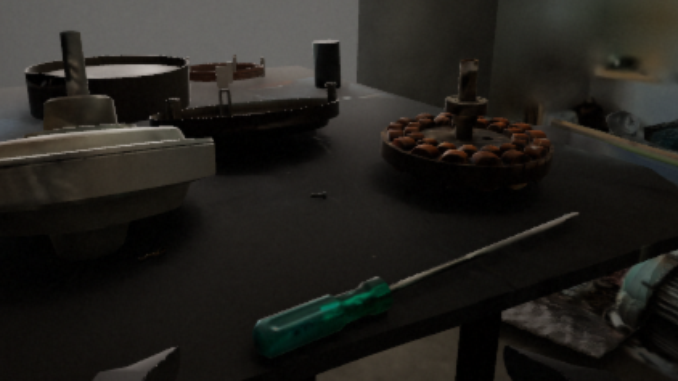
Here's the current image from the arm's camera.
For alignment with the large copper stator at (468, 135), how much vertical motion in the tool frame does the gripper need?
The TCP, moving up or down in the tool frame to center on the large copper stator, needs to go 2.8 inches up.
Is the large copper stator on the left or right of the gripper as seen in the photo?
The side of the gripper that the large copper stator is on is the right.
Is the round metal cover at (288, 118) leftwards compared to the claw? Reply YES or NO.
YES
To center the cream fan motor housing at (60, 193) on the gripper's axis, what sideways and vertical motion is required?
Aligning the claw with the cream fan motor housing at (60, 193) in the tool frame takes 5.5 inches left and 1.5 inches up.
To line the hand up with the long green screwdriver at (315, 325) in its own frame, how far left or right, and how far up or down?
In the gripper's frame, pointing the fingers straight at the long green screwdriver at (315, 325) calls for a shift of 0.2 inches left and 1.0 inches down.
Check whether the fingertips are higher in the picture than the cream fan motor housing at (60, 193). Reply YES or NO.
NO.
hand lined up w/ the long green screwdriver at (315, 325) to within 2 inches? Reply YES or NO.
YES
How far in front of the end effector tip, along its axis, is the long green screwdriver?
Along where the gripper points, the separation between its tips and the long green screwdriver is 3.4 inches.
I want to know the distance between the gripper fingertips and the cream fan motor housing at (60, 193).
The distance from the fingertips to the cream fan motor housing is 7.0 inches.
